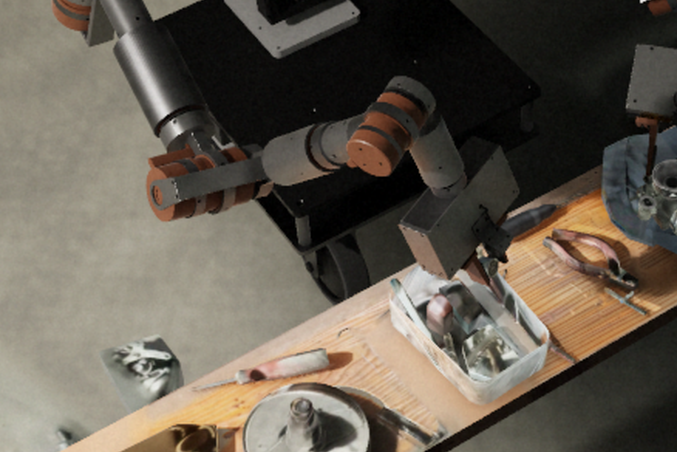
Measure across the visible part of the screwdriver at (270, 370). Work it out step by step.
True span ≈ 17.7 cm
Opposite edges: (187, 391), (327, 356)
Span in pixels = √((327 - 187)² + (391 - 356)²) = 144 px
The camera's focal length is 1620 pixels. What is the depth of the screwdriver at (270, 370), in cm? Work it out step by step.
Depth = focal length · true span / span in pixels = 1620 · 17.7 / 144 = 199.1 cm
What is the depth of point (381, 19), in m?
2.76
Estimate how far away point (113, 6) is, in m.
2.00
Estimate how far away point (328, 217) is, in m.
2.58
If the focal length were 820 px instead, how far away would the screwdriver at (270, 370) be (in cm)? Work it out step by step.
Depth = focal length · true span / span in pixels = 820 · 17.7 / 144 = 100.8 cm
